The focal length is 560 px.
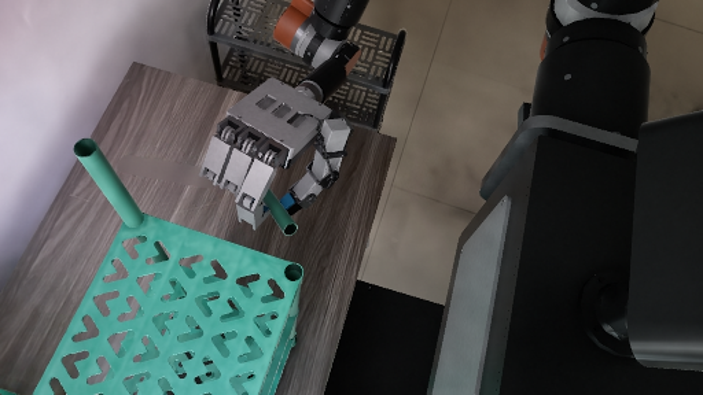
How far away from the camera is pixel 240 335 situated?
1.892 ft

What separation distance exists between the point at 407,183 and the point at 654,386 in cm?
156.9

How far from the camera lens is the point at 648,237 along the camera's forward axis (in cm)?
31.4

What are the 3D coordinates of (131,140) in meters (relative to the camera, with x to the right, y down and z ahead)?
(-0.449, -0.116, 1.137)

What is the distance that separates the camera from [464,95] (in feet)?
7.147

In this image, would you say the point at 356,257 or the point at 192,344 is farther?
the point at 356,257

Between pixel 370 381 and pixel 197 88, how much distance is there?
79.2 centimetres

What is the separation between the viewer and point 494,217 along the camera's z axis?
0.588 meters

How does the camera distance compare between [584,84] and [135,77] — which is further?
[135,77]

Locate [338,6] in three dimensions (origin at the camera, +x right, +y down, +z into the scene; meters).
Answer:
(-0.019, -0.279, 0.812)

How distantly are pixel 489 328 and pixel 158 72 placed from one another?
3.199ft

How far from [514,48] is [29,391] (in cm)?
205.4

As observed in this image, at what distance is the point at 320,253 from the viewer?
107.8cm

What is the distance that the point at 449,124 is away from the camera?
6.945 feet

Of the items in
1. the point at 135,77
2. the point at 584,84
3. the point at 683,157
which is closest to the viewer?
the point at 683,157

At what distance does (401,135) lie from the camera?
2076 mm

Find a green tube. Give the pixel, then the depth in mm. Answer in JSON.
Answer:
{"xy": [280, 213], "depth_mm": 765}

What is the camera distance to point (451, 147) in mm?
2075
